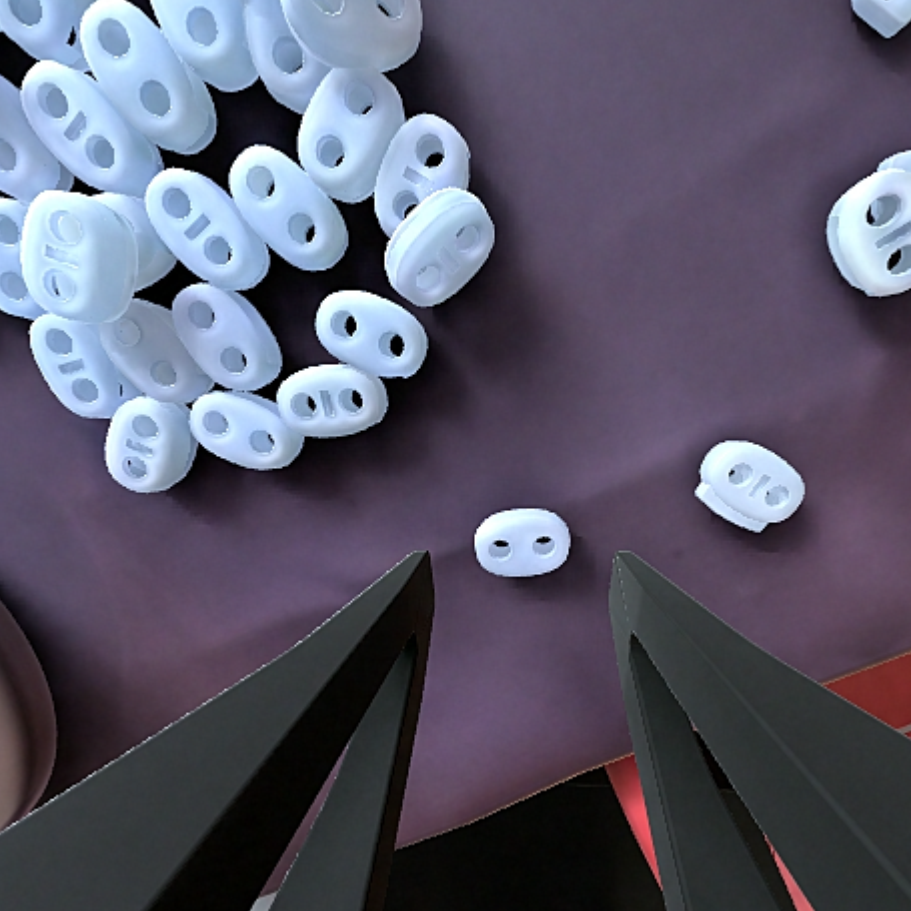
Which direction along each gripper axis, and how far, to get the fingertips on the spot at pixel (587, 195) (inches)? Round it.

right by 1, up by 3, forward by 1

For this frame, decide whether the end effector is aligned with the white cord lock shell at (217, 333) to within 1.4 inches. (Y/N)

N

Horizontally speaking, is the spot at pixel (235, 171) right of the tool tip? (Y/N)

N

